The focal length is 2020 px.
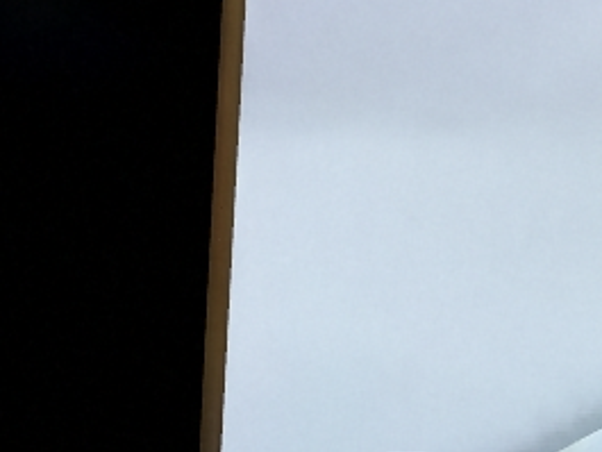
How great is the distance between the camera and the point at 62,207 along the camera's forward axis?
1088mm

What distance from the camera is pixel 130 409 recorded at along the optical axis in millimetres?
1144

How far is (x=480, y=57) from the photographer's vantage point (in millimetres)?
252

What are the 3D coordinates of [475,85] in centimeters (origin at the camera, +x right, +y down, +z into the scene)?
(2.2, -1.8, 25.3)

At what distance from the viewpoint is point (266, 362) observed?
26.8 cm

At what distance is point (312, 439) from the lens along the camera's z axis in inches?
10.78

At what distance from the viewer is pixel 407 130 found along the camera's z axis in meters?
0.255

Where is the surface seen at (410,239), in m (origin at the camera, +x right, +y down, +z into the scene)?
(0.014, 0.002, 0.262)

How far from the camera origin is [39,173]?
107.9 cm

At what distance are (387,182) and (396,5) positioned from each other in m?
0.024

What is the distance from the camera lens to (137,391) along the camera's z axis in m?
1.140

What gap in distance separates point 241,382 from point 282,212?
0.025m

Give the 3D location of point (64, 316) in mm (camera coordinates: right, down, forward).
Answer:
(-128, 49, 1116)

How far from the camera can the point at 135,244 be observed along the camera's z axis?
110.1 centimetres
